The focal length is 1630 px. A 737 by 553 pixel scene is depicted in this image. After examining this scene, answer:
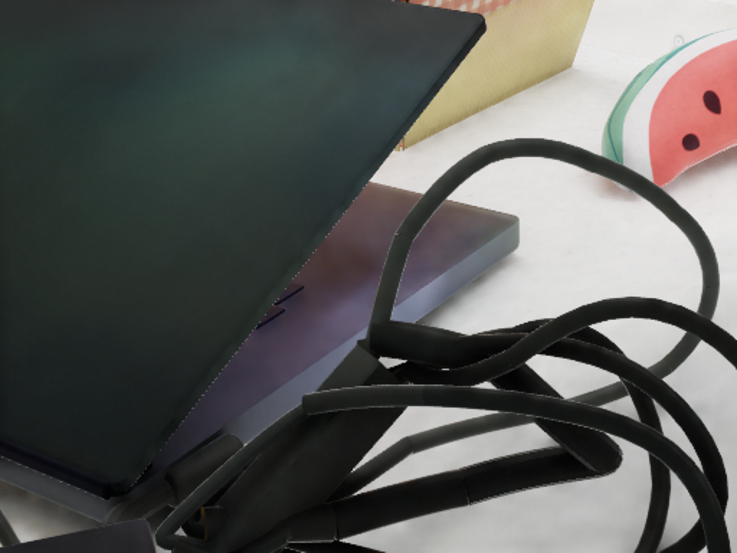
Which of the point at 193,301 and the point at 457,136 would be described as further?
the point at 457,136

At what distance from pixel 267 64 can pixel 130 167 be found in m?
0.068

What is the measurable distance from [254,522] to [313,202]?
0.483ft

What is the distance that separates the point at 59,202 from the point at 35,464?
0.409ft

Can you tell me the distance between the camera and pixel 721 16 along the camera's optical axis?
117.2cm

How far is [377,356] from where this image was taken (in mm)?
469

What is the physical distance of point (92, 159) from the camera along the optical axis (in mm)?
621

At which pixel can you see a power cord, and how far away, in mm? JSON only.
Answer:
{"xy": [487, 369], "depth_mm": 455}

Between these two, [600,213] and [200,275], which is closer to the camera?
[200,275]

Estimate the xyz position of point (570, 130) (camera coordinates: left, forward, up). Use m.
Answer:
(-0.098, 0.792, 0.071)

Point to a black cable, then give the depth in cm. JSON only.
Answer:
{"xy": [307, 477], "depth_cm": 45.8}

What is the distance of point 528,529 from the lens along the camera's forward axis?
0.502 meters

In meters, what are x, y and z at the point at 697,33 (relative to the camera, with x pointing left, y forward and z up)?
(-0.240, 1.192, 0.177)

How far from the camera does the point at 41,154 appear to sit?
24.91 inches

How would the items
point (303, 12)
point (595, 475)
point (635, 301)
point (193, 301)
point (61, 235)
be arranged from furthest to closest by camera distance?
1. point (303, 12)
2. point (61, 235)
3. point (193, 301)
4. point (595, 475)
5. point (635, 301)

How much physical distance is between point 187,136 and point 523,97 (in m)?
0.270

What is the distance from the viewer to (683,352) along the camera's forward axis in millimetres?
555

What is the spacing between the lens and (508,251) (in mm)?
663

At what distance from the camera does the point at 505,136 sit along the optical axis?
31.13 inches
